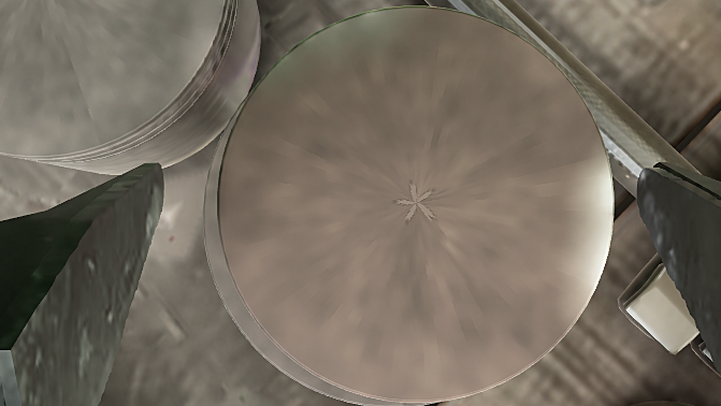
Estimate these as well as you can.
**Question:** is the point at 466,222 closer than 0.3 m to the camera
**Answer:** Yep.

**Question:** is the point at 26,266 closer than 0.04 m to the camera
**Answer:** Nope.

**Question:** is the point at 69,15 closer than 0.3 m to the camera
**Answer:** Yep.

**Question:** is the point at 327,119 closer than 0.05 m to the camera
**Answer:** Nope.

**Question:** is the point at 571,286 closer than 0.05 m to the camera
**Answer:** Nope.

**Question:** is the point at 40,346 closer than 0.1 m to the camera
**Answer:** Yep.

